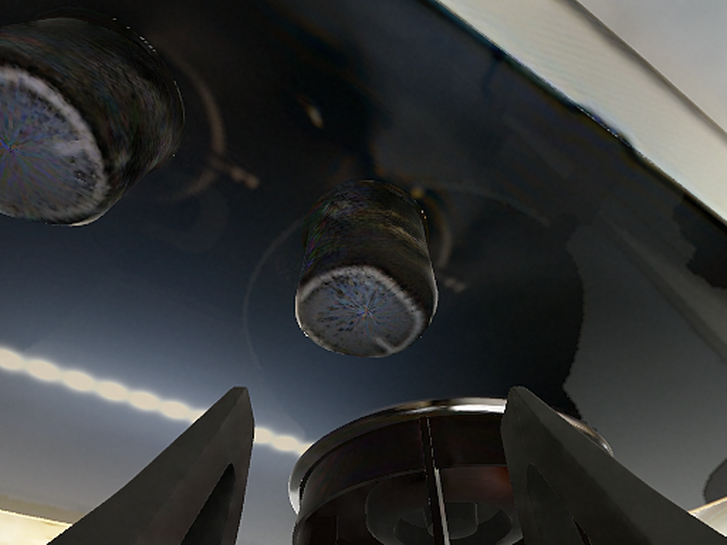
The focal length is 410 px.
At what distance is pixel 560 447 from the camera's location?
0.066 meters

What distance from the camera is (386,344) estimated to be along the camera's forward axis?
0.130 meters

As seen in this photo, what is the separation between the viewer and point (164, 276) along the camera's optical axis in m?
0.166

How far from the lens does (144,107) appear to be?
0.108 m

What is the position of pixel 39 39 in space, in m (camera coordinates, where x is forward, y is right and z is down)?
(0.090, -0.072, -0.052)

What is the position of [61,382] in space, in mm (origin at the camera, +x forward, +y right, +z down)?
(206, -153, 56)

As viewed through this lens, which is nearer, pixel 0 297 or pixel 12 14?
pixel 12 14

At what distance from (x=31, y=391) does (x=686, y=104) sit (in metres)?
0.308

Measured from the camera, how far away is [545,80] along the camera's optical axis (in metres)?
0.121

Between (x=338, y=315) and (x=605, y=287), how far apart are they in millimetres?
118

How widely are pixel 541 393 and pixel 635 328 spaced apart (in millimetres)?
56

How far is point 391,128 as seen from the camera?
0.427 feet

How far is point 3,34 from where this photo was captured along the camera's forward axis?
0.284ft

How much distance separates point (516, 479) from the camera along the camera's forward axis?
84mm

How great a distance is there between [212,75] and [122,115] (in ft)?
0.109

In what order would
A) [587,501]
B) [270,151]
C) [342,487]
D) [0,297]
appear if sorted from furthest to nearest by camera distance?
[342,487]
[0,297]
[270,151]
[587,501]

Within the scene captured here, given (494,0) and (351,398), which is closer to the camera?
(494,0)
